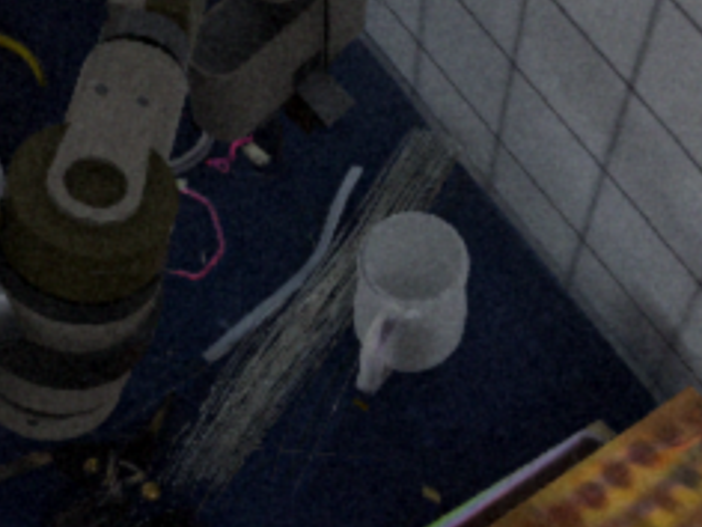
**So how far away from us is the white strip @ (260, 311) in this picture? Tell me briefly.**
The depth is 121.6 centimetres.

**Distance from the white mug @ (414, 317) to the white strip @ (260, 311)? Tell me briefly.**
roughly 15.6 centimetres

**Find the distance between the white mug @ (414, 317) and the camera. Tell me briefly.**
I'd estimate 110.6 centimetres.

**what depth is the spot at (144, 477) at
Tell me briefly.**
It's 114.8 centimetres away.

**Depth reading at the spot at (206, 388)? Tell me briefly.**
It's roughly 119.1 centimetres from the lens.

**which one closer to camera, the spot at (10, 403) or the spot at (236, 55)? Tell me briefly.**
Should be the spot at (10, 403).

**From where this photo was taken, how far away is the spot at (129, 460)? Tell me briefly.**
Approximately 115.6 centimetres.

